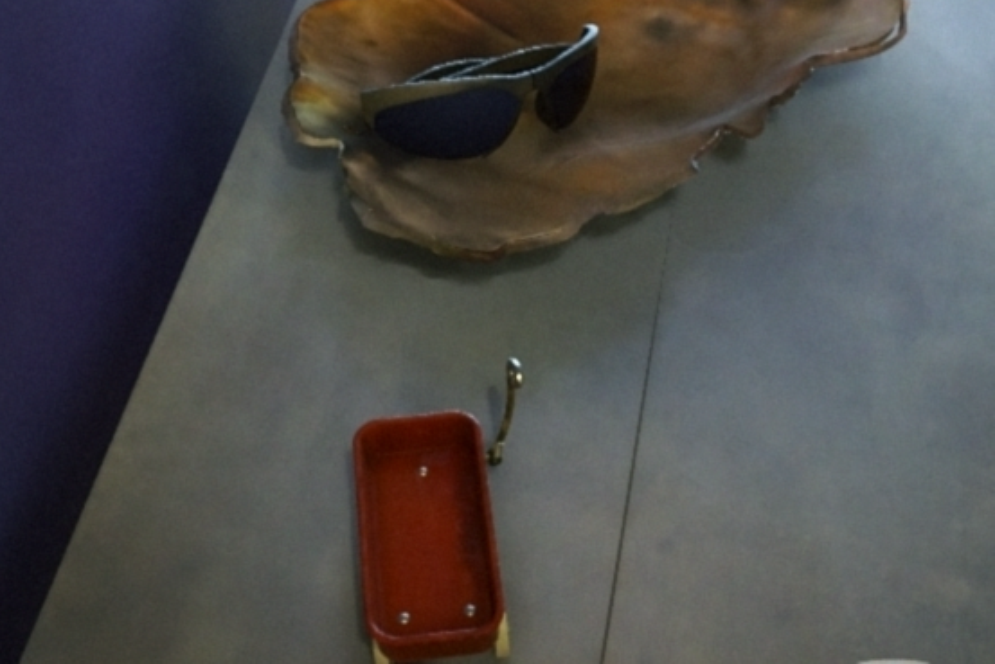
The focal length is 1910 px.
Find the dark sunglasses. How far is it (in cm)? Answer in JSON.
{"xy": [450, 105], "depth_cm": 86.5}
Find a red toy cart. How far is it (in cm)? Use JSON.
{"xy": [434, 605], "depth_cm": 70.2}
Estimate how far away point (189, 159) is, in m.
1.000
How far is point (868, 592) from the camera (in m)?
0.713
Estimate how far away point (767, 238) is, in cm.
85.7
